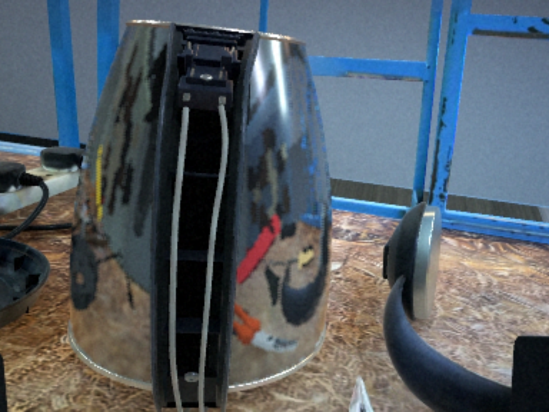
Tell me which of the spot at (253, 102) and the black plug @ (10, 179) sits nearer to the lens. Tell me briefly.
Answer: Pretty sure it's the spot at (253, 102).
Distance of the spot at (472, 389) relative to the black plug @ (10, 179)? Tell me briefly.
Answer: Straight line: 46.9 cm.
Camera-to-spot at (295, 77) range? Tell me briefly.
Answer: Roughly 27.6 cm from the viewpoint.
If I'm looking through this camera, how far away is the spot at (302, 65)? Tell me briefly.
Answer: It's 28.4 cm away.
